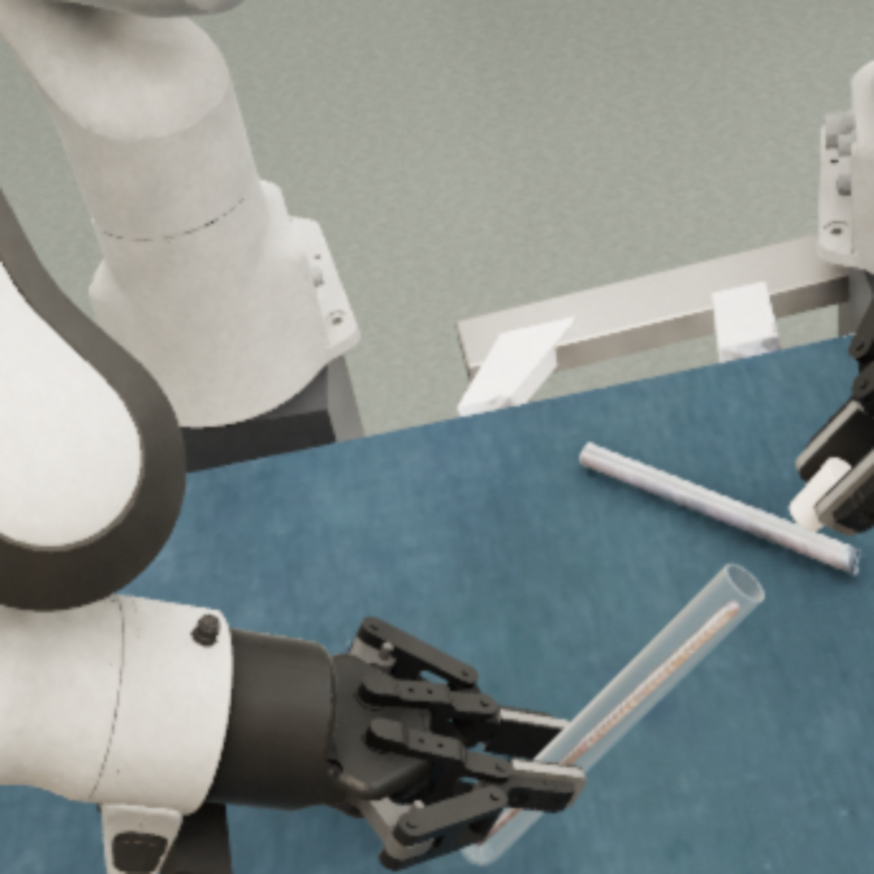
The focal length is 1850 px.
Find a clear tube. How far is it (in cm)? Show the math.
Location: (588, 743)
Edge pixels: (563, 764), (751, 575)
Span in pixels = √((751 - 563)² + (764 - 575)²) = 267 px
Real span ≈ 12.0 cm
Depth = focal length · real span / span in pixels = 1850 · 12.0 / 267 = 83.1 cm
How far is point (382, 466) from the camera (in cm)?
117.8
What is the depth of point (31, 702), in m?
0.726
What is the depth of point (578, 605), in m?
1.064
